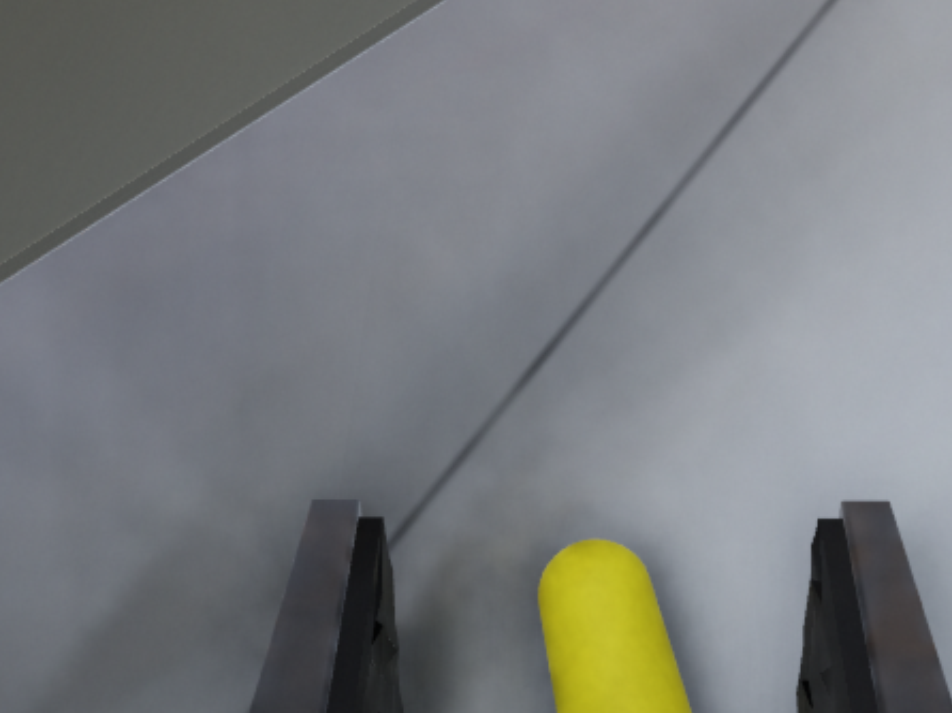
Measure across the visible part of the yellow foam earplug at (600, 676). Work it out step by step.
Actual span ≈ 1.1 cm
Edge pixels: (553, 688), (674, 658)
Span in pixels = √((674 - 553)² + (688 - 658)²) = 125 px
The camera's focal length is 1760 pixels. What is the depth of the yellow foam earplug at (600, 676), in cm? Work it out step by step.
Depth = focal length · actual span / span in pixels = 1760 · 1.1 / 125 = 15.5 cm
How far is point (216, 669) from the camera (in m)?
0.166
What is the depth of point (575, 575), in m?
0.158
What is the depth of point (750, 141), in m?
0.180
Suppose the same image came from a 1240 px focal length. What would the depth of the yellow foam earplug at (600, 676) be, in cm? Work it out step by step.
Depth = focal length · actual span / span in pixels = 1240 · 1.1 / 125 = 10.9 cm
